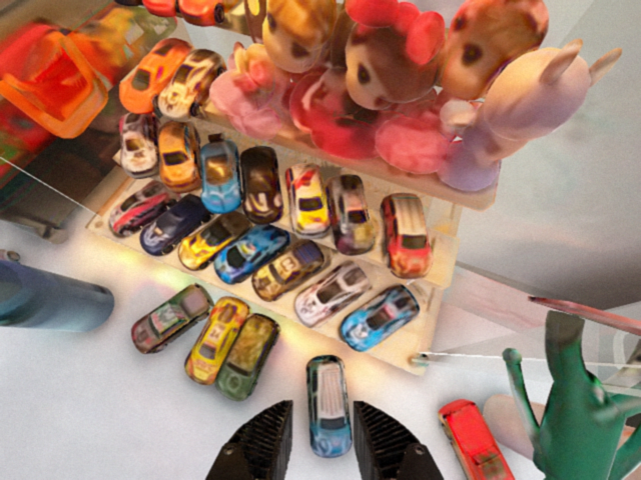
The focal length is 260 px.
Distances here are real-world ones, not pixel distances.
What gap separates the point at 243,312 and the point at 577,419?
195 millimetres

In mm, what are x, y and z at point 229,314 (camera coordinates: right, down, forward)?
(-74, 61, 208)

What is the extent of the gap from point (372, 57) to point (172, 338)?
0.24m

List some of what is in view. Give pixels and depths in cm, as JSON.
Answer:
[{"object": "green toy car", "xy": [235, 376], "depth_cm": 19.3}, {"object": "whitish racer", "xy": [326, 304], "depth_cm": 19.7}, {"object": "dark red toy car", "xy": [163, 331], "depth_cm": 20.1}]

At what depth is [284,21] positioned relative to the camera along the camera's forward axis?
0.13m

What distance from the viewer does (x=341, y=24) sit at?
0.14 meters

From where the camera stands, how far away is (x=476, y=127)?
0.13 meters

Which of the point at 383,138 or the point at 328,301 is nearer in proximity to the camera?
the point at 383,138

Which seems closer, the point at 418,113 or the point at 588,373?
the point at 588,373

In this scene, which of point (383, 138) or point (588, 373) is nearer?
point (588, 373)

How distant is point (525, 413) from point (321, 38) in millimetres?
179

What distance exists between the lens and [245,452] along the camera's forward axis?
0.11 meters

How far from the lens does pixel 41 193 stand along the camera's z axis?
23.0 cm

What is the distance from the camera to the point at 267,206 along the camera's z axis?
7.64 inches

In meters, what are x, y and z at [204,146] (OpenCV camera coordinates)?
(-0.097, -0.079, 0.215)

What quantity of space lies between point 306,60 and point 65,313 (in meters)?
0.24

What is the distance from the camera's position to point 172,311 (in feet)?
0.68

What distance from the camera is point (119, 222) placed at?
0.23m
